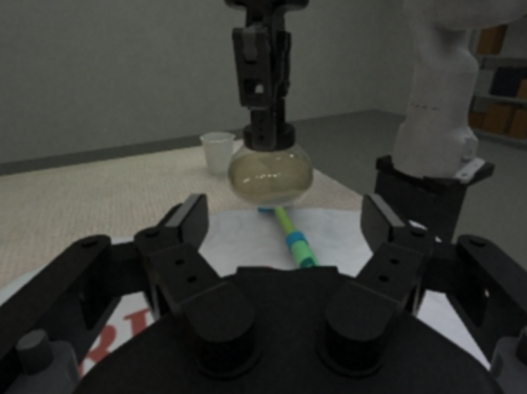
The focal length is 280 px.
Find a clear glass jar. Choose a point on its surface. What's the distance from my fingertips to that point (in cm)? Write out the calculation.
Where the fingertips would meet: at (285, 208), depth ≈ 15.3 cm
Clear glass jar: at (278, 177), depth ≈ 27.2 cm
Forward = object depth - fingertip depth = 27.2 - 15.3 = 11.9 cm
Right of the fingertips ≈ -0.8 cm
Down from the fingertips ≈ -1.3 cm
Distance = sqrt(forward^2 + right^2 + down^2) = sqrt(11.9^2 + (-0.8)^2 + (-1.3)^2) = 12.0 cm
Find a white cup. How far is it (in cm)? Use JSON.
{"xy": [218, 150], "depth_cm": 58.8}
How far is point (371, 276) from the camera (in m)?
0.07
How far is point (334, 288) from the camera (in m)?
0.08
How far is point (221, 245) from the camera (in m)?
0.40
